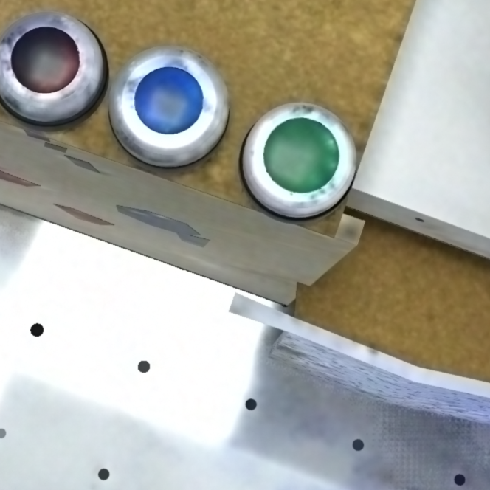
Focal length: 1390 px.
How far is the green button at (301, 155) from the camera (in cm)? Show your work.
Physical span ≈ 4.4 cm
Endpoints: (301, 118), (301, 193)
Span in the image = 193 - 118 = 75 px
Distance = focal length * physical span / span in the image = 1390 * 4.4 / 75 = 81.5 cm
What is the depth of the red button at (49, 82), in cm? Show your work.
Physical span ≈ 7.1 cm
Endpoints: (49, 11), (49, 131)
Span in the image = 131 - 11 = 120 px
Distance = focal length * physical span / span in the image = 1390 * 7.1 / 120 = 82.2 cm
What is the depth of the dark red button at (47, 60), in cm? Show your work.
Physical span ≈ 3.9 cm
Endpoints: (11, 60), (79, 60)
Span in the image = 79 - 11 = 68 px
Distance = focal length * physical span / span in the image = 1390 * 3.9 / 68 = 79.7 cm
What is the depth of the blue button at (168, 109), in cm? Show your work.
Physical span ≈ 7.5 cm
Endpoints: (168, 45), (168, 173)
Span in the image = 173 - 45 = 128 px
Distance = focal length * physical span / span in the image = 1390 * 7.5 / 128 = 81.4 cm
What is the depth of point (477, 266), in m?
1.072
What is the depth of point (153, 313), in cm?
123.5
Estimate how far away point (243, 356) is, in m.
1.231
